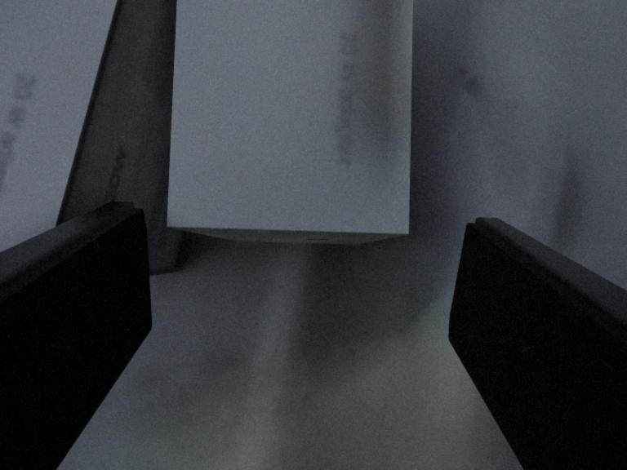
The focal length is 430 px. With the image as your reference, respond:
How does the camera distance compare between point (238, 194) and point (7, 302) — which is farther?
point (238, 194)

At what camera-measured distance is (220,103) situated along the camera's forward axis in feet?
0.257

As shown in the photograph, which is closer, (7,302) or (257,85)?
(7,302)

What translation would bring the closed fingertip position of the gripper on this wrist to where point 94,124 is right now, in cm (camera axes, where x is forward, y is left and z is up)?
(0.1, 4.0, 2.9)

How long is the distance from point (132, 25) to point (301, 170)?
4.6 centimetres

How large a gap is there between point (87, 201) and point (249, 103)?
0.038m

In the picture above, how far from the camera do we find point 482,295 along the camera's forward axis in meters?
0.068

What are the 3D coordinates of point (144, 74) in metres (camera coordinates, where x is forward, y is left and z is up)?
(0.096, 0.038, 0.036)

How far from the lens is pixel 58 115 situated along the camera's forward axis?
78 mm

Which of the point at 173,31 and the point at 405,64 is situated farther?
the point at 173,31

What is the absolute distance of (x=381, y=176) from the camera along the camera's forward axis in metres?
0.079

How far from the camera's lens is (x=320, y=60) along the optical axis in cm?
7.9

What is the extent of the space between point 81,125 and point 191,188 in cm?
2.3

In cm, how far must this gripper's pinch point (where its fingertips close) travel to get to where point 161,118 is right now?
6.2

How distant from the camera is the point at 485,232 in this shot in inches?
2.77

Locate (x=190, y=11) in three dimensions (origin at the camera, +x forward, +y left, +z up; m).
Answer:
(0.079, 0.023, 0.041)

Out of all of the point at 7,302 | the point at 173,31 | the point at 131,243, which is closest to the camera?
the point at 7,302

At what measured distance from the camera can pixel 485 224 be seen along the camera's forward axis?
7.4 centimetres

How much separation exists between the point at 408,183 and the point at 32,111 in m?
0.069

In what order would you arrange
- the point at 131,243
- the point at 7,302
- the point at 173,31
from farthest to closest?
the point at 173,31, the point at 131,243, the point at 7,302

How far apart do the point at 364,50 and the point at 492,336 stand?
5.5 cm

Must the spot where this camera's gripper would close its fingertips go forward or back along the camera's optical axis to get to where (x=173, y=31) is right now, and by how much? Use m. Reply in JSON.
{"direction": "forward", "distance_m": 0.026}

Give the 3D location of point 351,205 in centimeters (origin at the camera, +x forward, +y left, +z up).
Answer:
(7.8, -0.7, 0.5)

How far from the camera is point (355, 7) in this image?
8.0cm

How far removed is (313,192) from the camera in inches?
3.08

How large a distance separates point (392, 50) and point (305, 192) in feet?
0.102

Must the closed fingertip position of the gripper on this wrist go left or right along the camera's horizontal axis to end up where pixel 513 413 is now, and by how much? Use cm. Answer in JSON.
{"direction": "right", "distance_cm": 2.8}
